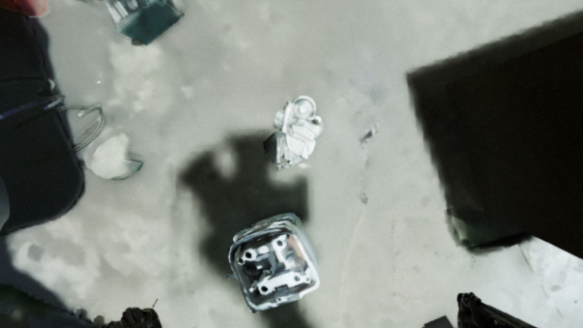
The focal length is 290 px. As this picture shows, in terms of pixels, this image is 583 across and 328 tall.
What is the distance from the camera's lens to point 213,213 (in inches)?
20.53

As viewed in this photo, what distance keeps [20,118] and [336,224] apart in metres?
0.585

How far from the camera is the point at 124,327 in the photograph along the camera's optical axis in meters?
0.076

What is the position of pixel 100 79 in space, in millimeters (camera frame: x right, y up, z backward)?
(-323, 142, -520)

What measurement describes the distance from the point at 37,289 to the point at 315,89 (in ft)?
2.097

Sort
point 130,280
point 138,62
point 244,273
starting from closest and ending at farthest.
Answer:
point 244,273 → point 138,62 → point 130,280

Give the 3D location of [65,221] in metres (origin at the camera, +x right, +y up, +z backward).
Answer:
(-0.409, -0.105, -0.555)

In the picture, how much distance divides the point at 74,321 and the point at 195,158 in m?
0.400

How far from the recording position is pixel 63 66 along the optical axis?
52.5 cm

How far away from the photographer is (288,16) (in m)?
0.473

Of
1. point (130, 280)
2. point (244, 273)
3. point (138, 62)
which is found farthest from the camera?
point (130, 280)

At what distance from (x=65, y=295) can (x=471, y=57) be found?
0.834 metres

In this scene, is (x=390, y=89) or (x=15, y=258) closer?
(x=390, y=89)

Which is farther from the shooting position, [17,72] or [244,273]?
[17,72]

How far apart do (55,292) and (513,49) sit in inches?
35.80

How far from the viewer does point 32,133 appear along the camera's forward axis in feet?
1.784

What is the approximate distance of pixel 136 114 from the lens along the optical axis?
1.702 ft

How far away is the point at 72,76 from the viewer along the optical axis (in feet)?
1.721

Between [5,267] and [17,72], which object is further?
[5,267]

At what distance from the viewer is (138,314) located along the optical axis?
3.22 inches

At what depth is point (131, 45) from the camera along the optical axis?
0.508 m

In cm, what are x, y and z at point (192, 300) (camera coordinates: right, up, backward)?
(-17.9, -25.2, -54.3)

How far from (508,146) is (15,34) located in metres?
0.782
